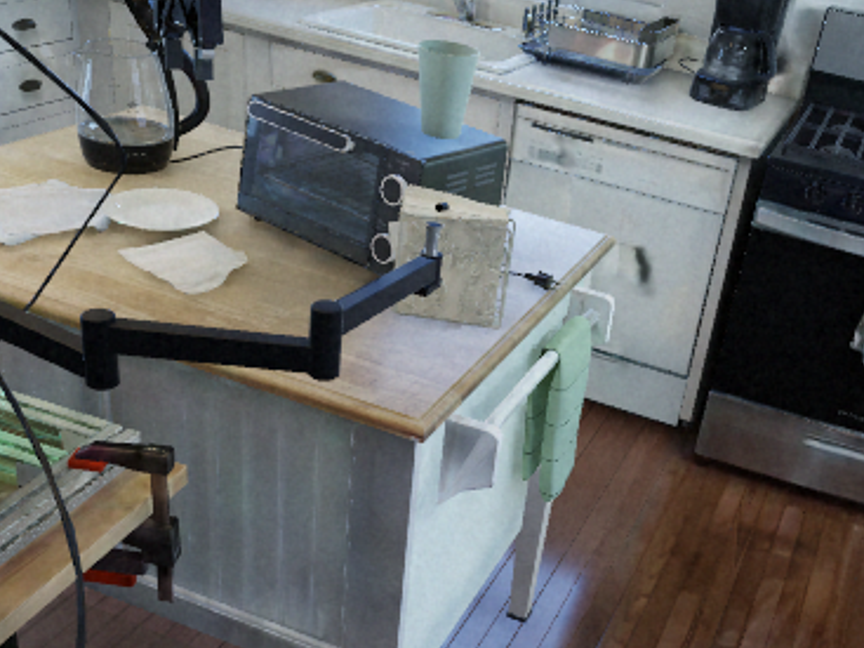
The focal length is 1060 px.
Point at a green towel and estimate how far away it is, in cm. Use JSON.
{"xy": [561, 415], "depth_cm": 175.5}
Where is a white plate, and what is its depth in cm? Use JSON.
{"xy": [170, 201], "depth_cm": 173.9}
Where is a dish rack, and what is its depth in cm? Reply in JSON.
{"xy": [589, 43], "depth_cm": 291.5}
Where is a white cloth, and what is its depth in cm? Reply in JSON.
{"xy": [5, 210], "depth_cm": 159.8}
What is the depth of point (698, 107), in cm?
286.4
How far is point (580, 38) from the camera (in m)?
2.92
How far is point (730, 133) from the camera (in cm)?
268.5
